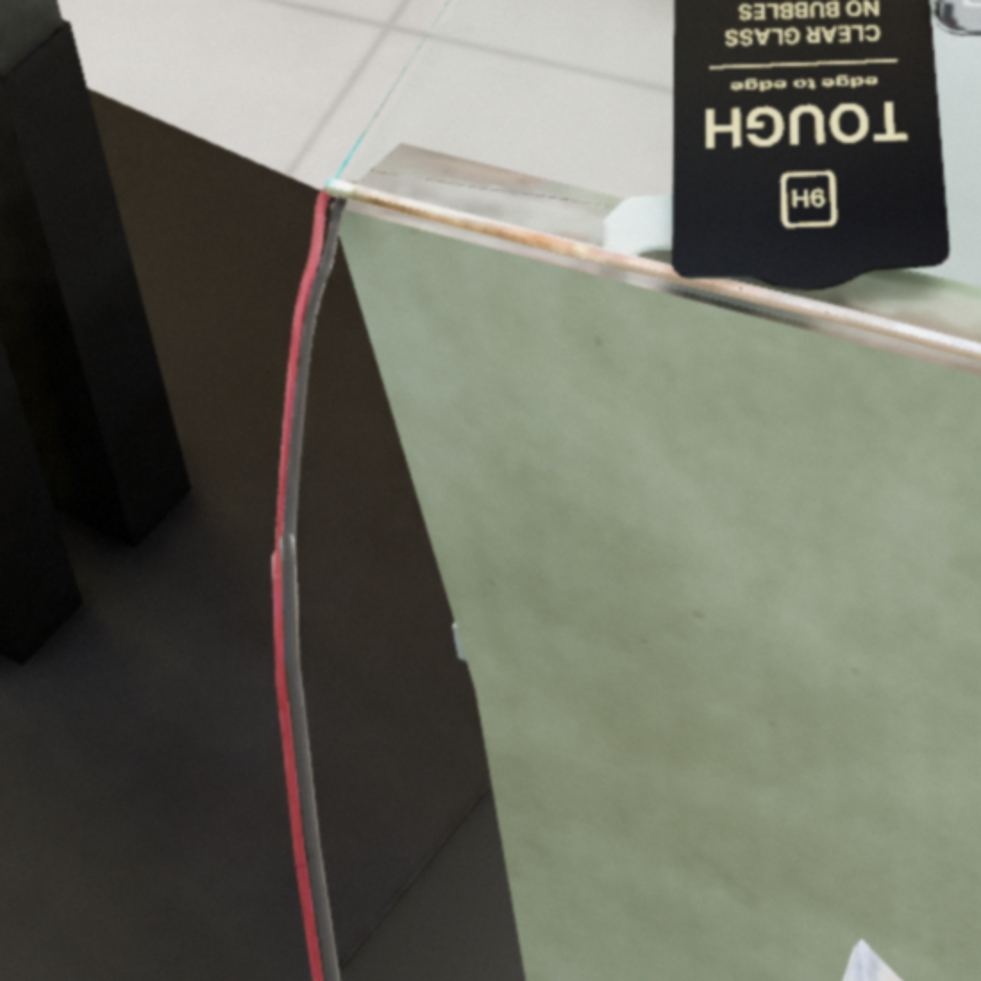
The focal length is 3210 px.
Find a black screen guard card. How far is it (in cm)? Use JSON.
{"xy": [826, 77], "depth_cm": 86.5}
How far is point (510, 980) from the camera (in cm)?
177.1
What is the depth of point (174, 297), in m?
1.914
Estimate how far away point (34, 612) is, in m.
1.717
